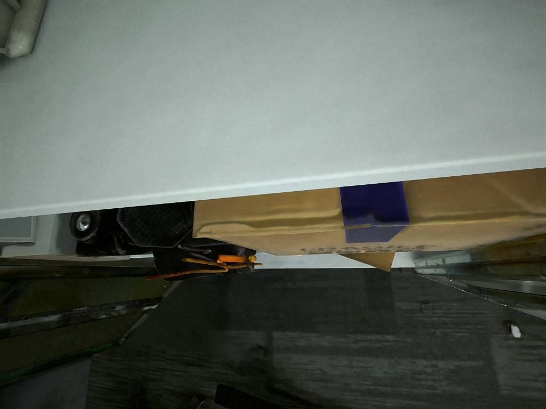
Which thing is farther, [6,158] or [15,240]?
[15,240]

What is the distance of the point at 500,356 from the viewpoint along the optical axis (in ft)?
2.932

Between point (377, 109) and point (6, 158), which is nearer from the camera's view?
point (377, 109)

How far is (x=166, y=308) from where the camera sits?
129.1 cm

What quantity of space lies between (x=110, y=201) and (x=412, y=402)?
3.905ft

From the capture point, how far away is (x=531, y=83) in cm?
10.1

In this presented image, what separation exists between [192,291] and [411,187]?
1241 mm

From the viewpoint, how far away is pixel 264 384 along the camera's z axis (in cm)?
108.4

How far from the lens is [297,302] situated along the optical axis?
3.677 feet

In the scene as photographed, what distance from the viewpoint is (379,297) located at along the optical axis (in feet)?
3.402

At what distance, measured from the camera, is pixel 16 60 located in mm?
210

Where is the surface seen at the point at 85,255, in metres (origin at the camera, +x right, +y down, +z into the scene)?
(-0.360, 0.099, 0.515)

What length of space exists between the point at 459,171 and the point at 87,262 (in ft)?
2.692

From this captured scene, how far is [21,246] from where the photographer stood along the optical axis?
50.7cm

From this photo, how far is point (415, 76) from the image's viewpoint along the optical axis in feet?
0.377

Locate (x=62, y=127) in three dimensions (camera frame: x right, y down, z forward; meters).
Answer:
(-0.137, -0.051, 0.175)

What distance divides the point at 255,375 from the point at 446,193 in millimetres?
1163

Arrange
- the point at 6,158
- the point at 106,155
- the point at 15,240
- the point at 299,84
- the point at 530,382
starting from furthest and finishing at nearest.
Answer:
the point at 530,382 > the point at 15,240 > the point at 6,158 > the point at 106,155 > the point at 299,84

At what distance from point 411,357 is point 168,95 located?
1.156 metres

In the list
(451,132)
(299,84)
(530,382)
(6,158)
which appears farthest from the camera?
(530,382)

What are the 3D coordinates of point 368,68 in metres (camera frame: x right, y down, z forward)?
(0.043, -0.062, 0.122)

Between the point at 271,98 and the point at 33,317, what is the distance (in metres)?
0.878

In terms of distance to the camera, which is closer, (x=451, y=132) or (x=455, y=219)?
(x=451, y=132)
